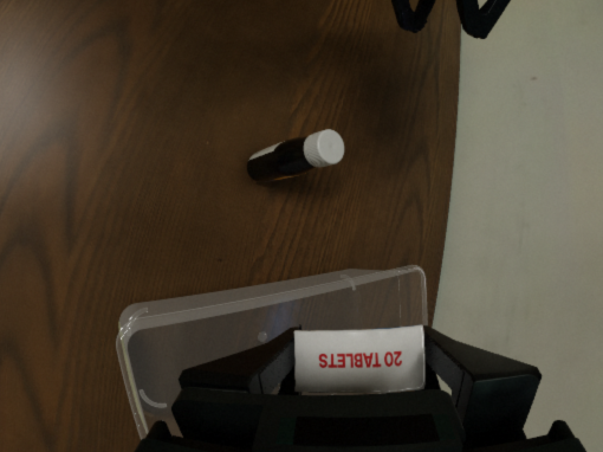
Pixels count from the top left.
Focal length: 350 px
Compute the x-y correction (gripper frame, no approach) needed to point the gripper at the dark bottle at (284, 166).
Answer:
left 2.5 in, up 2.3 in
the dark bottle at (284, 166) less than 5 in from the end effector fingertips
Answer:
no
